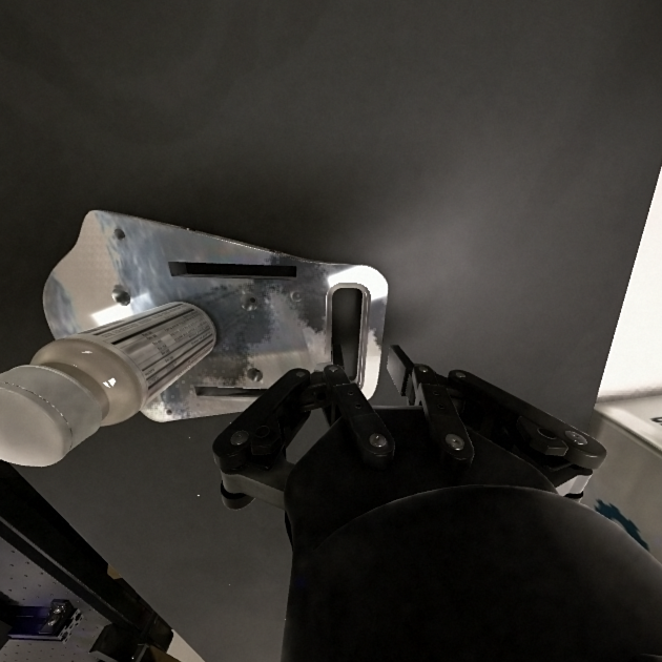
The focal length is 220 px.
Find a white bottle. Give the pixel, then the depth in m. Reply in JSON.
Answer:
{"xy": [146, 368], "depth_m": 0.116}

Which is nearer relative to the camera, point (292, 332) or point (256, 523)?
point (292, 332)

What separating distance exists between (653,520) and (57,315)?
0.575 metres

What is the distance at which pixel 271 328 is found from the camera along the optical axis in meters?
0.183

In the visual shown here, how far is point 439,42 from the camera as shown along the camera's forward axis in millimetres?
133

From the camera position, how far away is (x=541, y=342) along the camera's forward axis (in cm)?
20.3

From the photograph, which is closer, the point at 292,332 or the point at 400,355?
the point at 400,355

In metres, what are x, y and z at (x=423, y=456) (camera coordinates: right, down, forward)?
(0.031, 0.042, 0.073)

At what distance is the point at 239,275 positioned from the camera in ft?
0.606

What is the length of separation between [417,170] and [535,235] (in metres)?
0.109

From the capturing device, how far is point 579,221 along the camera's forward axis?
6.56 inches

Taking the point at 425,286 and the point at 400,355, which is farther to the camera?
the point at 425,286

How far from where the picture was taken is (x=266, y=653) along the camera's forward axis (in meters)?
0.469

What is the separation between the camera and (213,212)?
0.558 feet

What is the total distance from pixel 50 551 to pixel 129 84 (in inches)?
25.27

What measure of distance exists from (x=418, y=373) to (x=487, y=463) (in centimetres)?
5.4

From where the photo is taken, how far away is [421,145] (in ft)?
0.499

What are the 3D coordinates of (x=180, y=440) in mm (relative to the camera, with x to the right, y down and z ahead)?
(-176, 128, 256)
